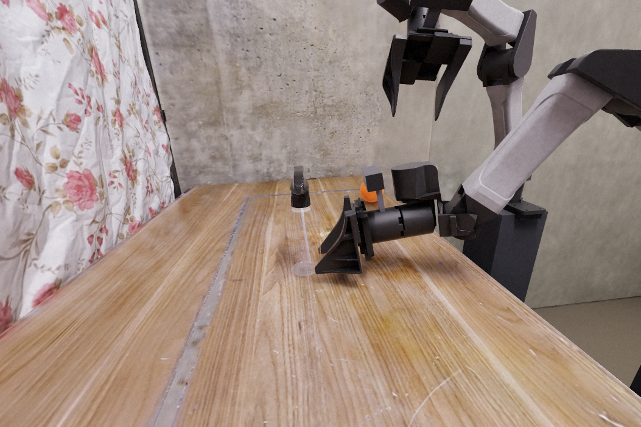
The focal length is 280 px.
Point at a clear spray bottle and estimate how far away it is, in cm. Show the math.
Position in the image: (302, 254)
Edge pixels: (301, 208), (304, 276)
Span in pixels = sqrt((304 - 301)^2 + (276 - 208)^2) = 68 px
Physical span: about 12.0 cm
Distance = focal length * physical span / span in pixels = 280 * 12.0 / 68 = 49.4 cm
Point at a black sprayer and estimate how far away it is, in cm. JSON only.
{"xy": [297, 197], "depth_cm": 45.4}
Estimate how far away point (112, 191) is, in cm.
66.4
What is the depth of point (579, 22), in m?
1.143
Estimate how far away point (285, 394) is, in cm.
29.0
